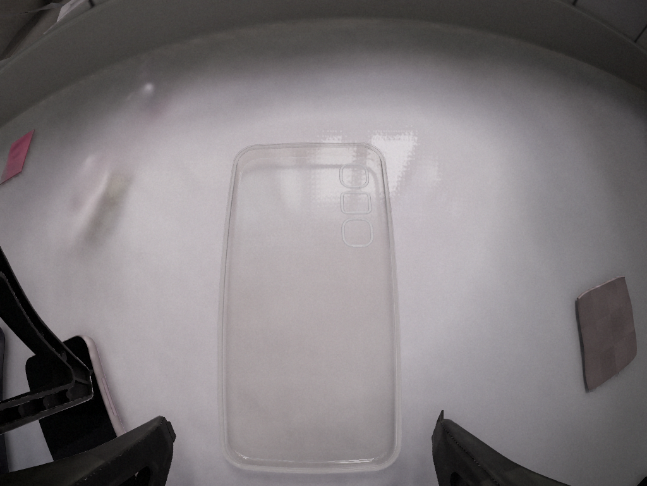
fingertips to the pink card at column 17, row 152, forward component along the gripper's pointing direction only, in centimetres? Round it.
11 centimetres
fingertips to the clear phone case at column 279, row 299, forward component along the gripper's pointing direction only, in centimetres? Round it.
5 centimetres
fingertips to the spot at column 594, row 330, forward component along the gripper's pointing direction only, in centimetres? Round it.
4 centimetres
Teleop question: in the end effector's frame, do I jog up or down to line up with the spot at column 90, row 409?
down
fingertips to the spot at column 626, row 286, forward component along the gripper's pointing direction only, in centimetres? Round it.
5 centimetres
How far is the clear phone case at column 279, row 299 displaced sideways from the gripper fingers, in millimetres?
left 11 millimetres
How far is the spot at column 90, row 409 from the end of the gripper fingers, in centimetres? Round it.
11 centimetres
